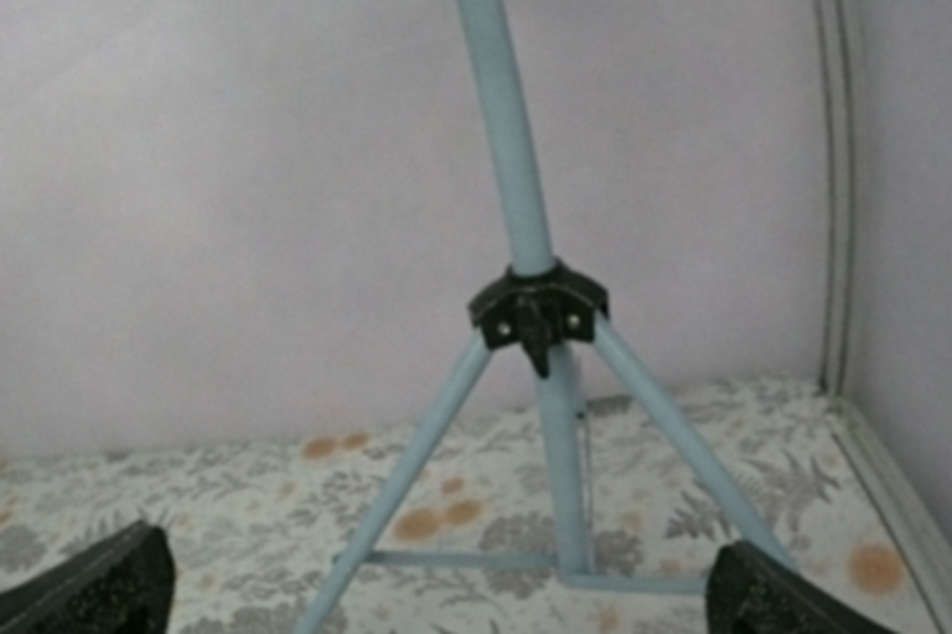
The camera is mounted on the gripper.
<question>Relative to the TCP, is point (x=653, y=538) off to the right?
A. Yes
B. No</question>
<answer>A</answer>
<question>Is point (x=506, y=630) sitting left or right of the fingertips?
A. left
B. right</question>
<answer>B</answer>
<question>How much more forward travel do the fingers need to be level with point (x=653, y=538)?
A. 25.7 cm
B. 12.2 cm</question>
<answer>A</answer>
<question>How far forward must the end effector still travel before its fingertips draw even with point (x=506, y=630)?
A. 43.0 cm
B. 94.1 cm
C. 19.6 cm</question>
<answer>C</answer>
